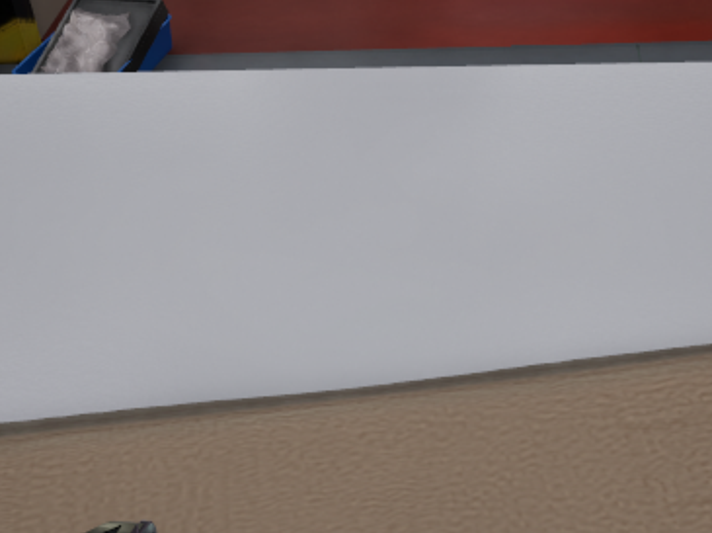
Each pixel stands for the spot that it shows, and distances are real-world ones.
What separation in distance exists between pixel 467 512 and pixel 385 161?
19.5cm

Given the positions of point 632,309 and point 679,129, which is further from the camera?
point 679,129

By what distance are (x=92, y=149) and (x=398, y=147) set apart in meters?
0.137

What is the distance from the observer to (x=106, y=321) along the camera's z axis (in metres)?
0.410

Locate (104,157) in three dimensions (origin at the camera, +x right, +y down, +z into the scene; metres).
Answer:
(-0.111, -0.048, 0.494)

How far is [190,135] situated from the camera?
0.503 m

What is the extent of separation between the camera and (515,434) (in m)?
0.341

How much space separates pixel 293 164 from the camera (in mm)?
479

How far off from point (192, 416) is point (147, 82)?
235 mm

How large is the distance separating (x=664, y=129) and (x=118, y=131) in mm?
243

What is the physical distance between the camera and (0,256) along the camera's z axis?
17.48 inches

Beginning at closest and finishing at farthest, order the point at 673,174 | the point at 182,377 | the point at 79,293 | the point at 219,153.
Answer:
the point at 182,377, the point at 79,293, the point at 673,174, the point at 219,153

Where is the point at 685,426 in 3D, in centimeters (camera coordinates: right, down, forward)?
(10.0, 4.8, 33.8)

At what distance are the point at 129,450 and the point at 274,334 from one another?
73mm

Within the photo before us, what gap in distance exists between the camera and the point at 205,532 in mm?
321

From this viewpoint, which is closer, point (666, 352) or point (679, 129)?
point (666, 352)

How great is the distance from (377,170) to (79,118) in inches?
5.91

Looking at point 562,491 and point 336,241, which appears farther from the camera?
point 336,241

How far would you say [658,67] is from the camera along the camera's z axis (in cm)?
52.0

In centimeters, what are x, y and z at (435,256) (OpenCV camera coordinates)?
(3.0, -0.4, 42.5)

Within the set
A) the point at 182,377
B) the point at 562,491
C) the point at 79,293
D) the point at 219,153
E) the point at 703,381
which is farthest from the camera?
the point at 219,153

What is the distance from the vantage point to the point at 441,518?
0.320 metres

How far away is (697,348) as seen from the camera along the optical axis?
36.8 cm
